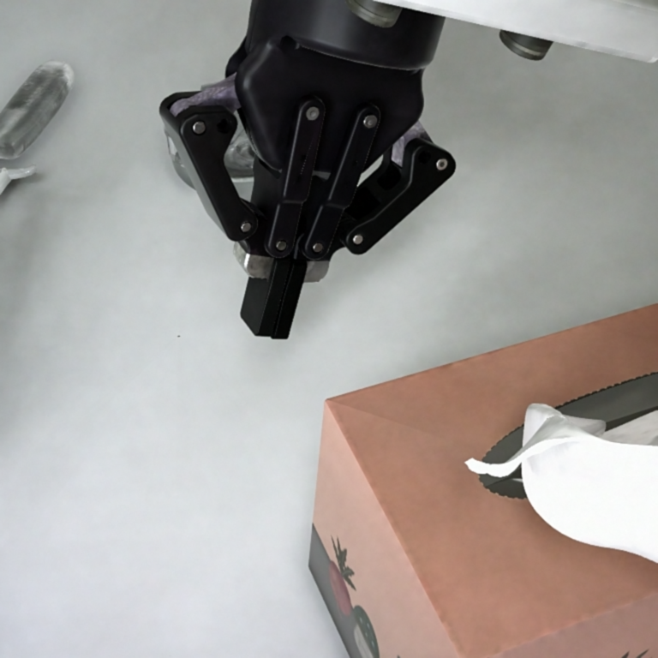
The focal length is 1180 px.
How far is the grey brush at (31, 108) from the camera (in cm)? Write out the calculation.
Actual span ~ 2.8 cm
Endpoints: (13, 95), (49, 122)
Span in the image = sqrt((49 - 13)**2 + (122 - 95)**2) = 45 px
Depth = focal length * actual span / span in the image = 1180 * 2.8 / 45 = 73.4 cm
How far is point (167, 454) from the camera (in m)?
0.565
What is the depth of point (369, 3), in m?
0.372
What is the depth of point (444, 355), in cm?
61.9
